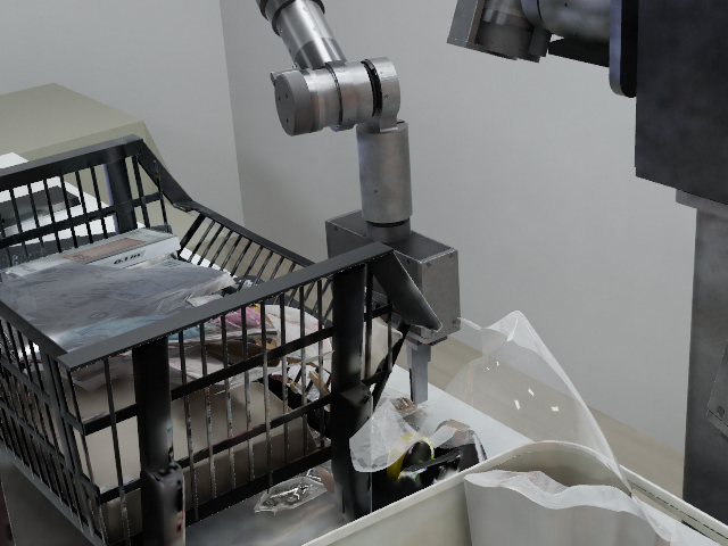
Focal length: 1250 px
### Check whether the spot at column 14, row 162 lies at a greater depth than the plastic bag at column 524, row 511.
Yes

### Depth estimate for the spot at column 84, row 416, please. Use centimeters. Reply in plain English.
Looks like 107.6 centimetres.

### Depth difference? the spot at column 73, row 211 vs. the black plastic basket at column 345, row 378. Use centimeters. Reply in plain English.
About 81.0 centimetres further away.

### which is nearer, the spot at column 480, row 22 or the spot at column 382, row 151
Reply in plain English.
The spot at column 382, row 151 is nearer.

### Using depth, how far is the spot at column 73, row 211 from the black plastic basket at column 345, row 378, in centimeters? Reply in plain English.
I'd say 92.8 centimetres.

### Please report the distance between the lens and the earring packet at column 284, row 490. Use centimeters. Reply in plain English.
Estimated at 111.2 centimetres.

